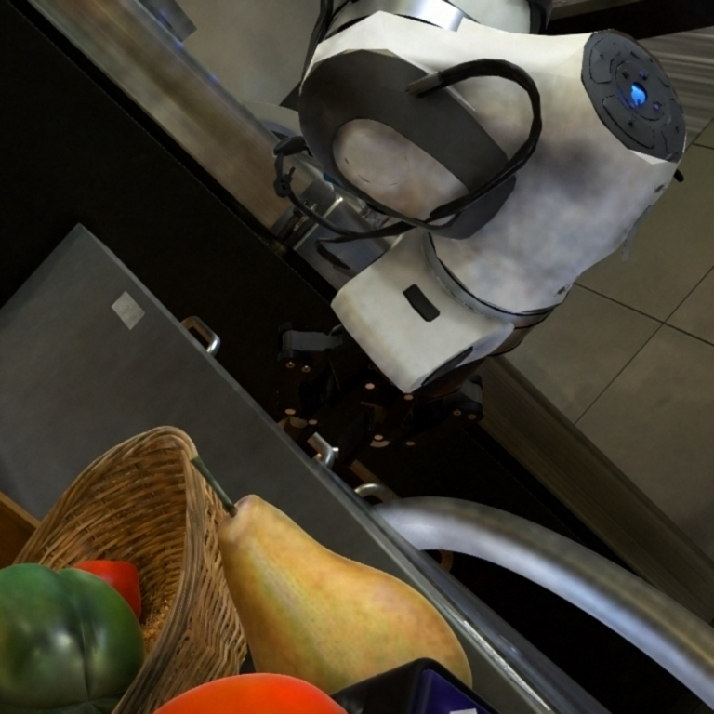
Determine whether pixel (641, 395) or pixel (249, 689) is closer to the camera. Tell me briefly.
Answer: Looks like pixel (249, 689).
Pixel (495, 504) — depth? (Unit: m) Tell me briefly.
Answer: 1.609 m or so.
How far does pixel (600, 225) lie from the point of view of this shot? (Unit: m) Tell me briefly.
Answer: Approximately 0.771 m.
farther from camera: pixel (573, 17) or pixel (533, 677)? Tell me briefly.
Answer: It would be pixel (573, 17).
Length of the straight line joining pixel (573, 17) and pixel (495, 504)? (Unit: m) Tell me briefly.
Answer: Straight line: 0.608 m.
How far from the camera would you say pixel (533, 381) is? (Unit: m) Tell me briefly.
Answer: 2.465 m from the camera.
